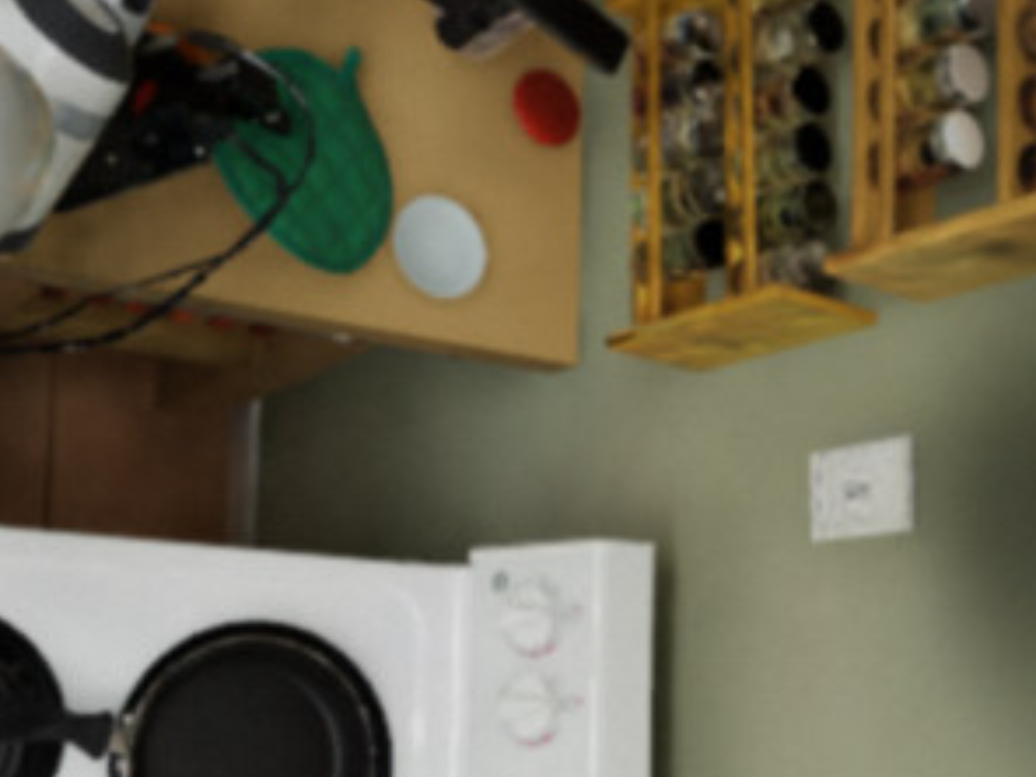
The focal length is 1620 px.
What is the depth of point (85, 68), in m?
1.018
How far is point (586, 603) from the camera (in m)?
1.301
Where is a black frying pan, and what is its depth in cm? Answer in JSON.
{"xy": [260, 736], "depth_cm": 135.5}
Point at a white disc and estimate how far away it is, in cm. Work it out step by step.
Position in the image: (456, 260)
Opposite edges: (403, 210), (475, 282)
Apparent size = sqrt((475 - 403)**2 + (282 - 210)**2) = 102 px
Actual size ~ 9.2 cm
Depth = focal length * actual size / apparent size = 1620 * 9.2 / 102 = 146.1 cm
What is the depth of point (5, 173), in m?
0.775
